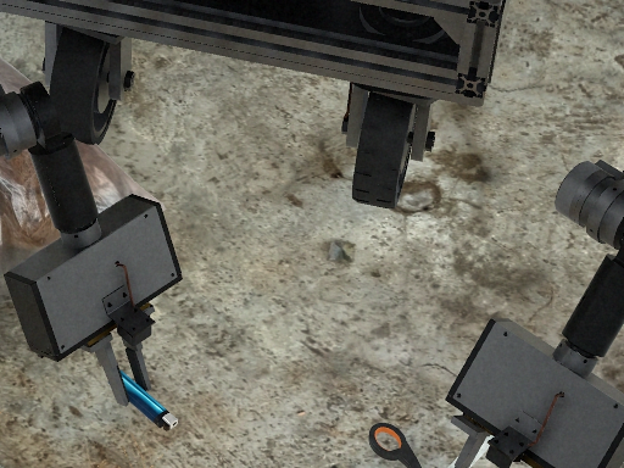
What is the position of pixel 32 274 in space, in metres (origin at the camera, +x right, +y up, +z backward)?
(-0.248, -0.036, -2.097)

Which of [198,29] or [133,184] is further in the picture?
[133,184]

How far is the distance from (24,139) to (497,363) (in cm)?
45.1

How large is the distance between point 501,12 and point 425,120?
0.23 m

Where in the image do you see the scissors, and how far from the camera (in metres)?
[407, 455], 2.227 metres

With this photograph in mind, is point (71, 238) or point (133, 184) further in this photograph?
point (133, 184)

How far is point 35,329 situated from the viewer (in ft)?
6.95

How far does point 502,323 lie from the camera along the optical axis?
6.676 feet

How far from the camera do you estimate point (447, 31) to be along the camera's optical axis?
2.17m

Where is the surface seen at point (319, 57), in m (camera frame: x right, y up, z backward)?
(0.007, 0.165, -2.225)

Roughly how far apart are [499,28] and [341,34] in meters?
0.16

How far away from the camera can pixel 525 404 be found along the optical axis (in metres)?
2.01

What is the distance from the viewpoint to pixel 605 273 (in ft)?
6.52

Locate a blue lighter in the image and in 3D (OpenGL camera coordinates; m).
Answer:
[168, 421], at (-0.132, -0.173, -2.192)

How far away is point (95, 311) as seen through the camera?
2136 mm

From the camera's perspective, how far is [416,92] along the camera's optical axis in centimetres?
222.9

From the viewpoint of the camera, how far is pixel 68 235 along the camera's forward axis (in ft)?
6.94

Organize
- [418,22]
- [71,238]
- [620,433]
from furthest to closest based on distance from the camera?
[418,22], [71,238], [620,433]

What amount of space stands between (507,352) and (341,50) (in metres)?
0.36
